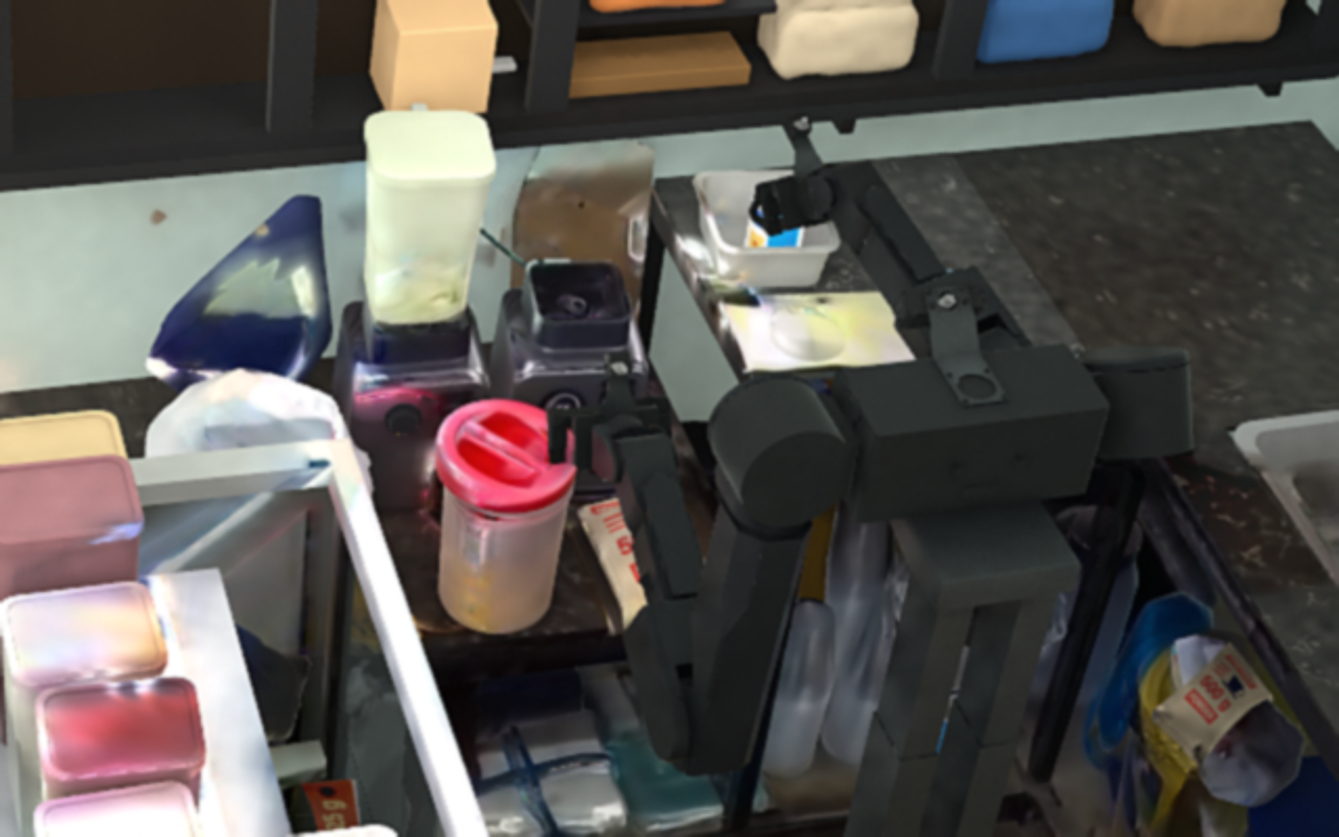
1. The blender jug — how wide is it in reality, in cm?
Roughly 14 cm.
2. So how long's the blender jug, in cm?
25 cm.
